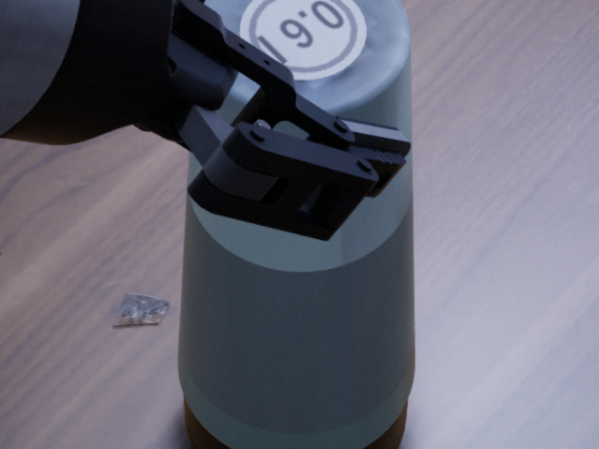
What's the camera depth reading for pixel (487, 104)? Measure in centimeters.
104.8
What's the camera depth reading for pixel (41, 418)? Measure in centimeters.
95.6
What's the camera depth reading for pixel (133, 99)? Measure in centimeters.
66.6
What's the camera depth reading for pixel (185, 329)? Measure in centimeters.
88.5
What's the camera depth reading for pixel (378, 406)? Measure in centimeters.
89.1
